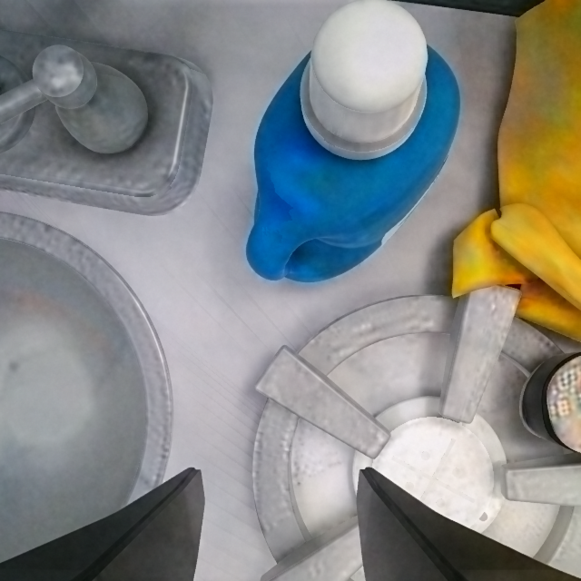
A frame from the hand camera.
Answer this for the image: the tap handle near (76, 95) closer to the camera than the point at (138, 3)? yes
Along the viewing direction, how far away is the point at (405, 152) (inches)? Approximately 4.9 in.
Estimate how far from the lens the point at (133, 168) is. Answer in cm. Close to 21.3 cm.
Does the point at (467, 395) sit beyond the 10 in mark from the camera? no
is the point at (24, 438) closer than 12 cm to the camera no
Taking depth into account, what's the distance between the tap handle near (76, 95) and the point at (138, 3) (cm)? Roughly 8.0 cm.
